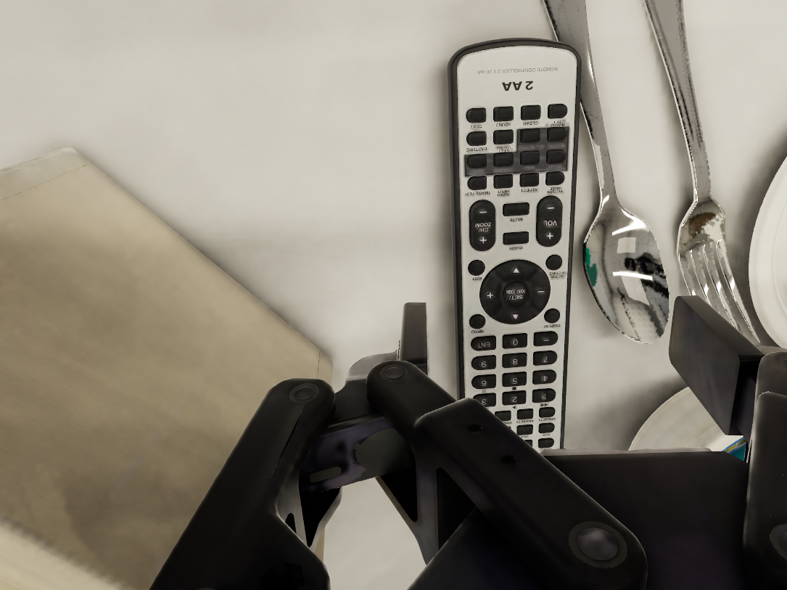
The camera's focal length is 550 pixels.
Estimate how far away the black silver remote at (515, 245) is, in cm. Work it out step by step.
Physical size ≈ 5.1 cm
Opposite edges: (451, 245), (573, 245)
Size in the image = 573 - 451 = 122 px
Distance from the camera = focal length * physical size / size in the image = 550 * 5.1 / 122 = 23.0 cm
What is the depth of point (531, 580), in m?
0.071
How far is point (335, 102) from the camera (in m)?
0.218
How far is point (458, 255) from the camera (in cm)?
22.5
